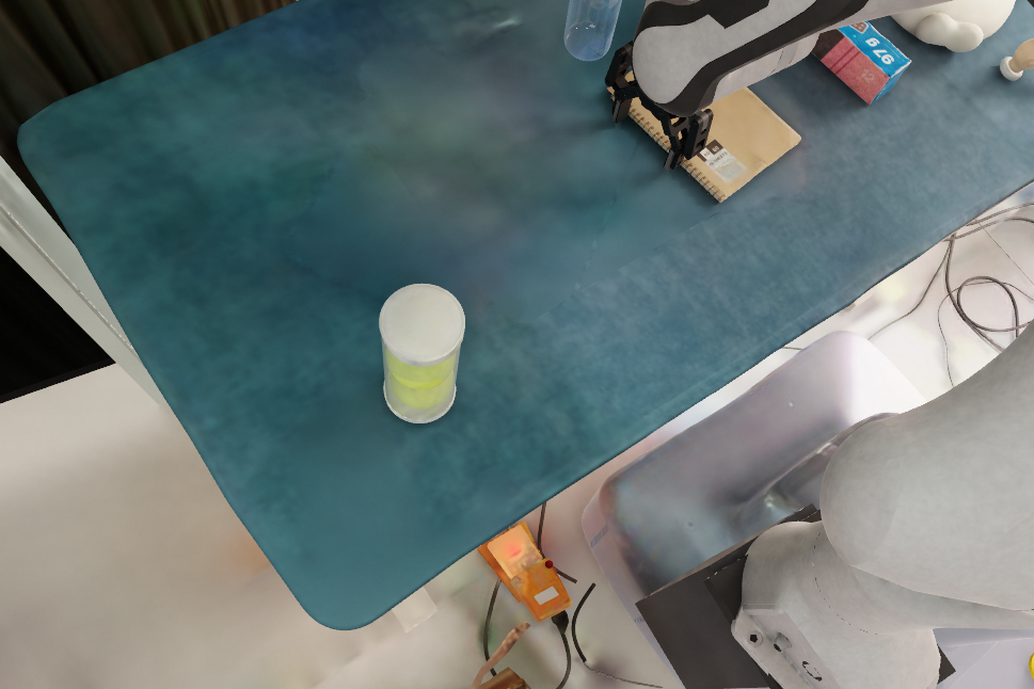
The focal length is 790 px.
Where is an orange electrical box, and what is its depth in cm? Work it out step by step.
Location: (534, 576)
Opposite edges: (499, 534), (565, 631)
Apparent size = √((565 - 499)² + (631 - 534)²) = 117 px
Actual size ≈ 21.3 cm
Distance = focal length · actual size / apparent size = 790 · 21.3 / 117 = 143.8 cm
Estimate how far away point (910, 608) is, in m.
0.590
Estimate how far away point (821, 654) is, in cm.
72.1
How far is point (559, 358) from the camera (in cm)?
89.6
